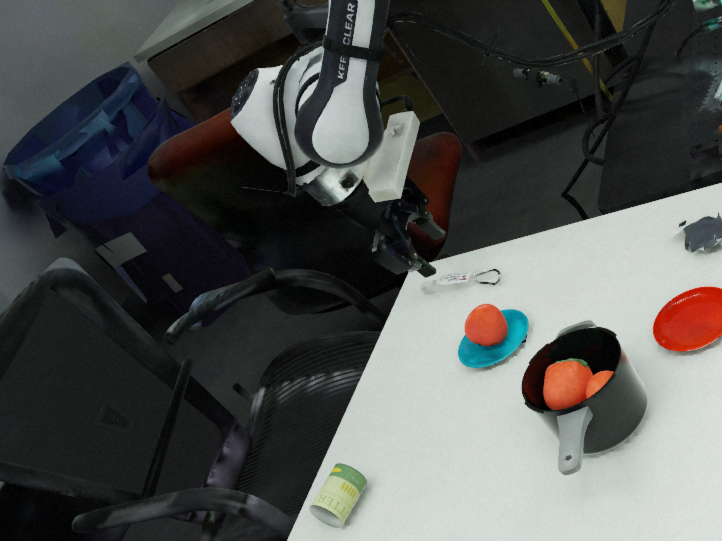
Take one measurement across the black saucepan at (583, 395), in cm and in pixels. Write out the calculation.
Physical size ≈ 13.3 cm
Opposite edges: (553, 341), (612, 447)
Apparent size = √((612 - 553)² + (447 - 341)²) = 121 px
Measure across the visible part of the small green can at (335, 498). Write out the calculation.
Physical size ≈ 7.1 cm
Opposite edges: (322, 521), (354, 469)
Apparent size = √((354 - 322)² + (521 - 469)²) = 61 px
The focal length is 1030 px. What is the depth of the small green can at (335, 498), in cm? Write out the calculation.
Depth = focal length × physical size / apparent size = 1030 × 7.1 / 61 = 119.9 cm
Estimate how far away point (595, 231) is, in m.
1.36
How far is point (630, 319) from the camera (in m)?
1.19
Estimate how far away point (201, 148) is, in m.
2.14
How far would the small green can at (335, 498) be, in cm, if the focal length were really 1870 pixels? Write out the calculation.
Depth = focal length × physical size / apparent size = 1870 × 7.1 / 61 = 217.7 cm
